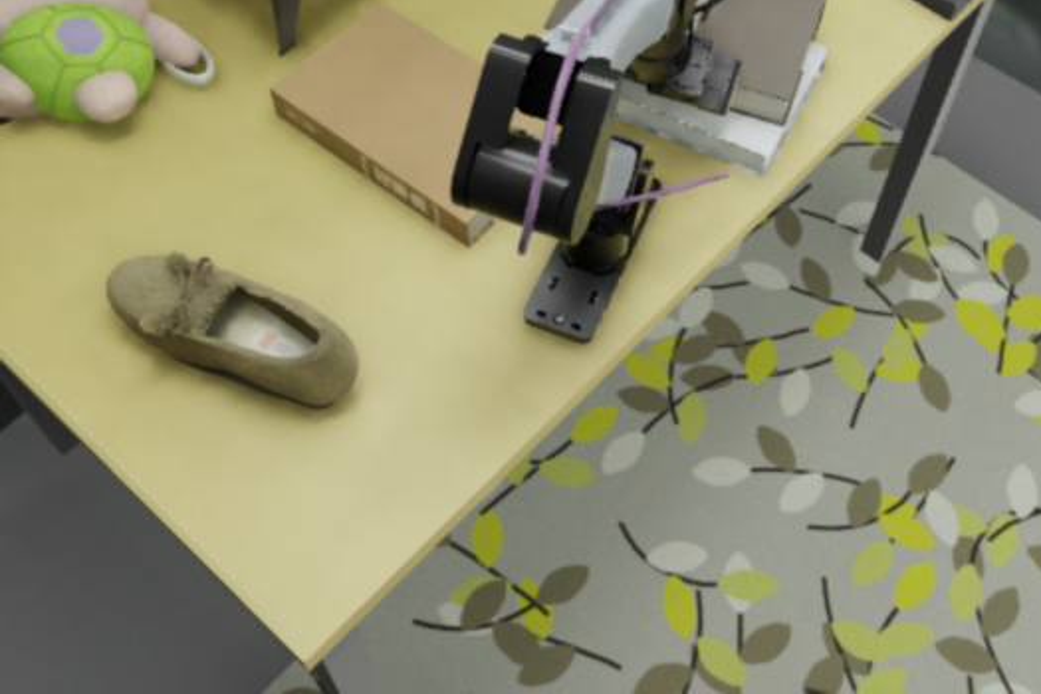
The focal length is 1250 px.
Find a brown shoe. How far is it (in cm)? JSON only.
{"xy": [244, 332], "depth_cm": 112.1}
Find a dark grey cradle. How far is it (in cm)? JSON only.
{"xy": [946, 0], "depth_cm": 141.6}
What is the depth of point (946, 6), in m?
1.42
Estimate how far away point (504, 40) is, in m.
0.85
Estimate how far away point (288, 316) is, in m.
1.12
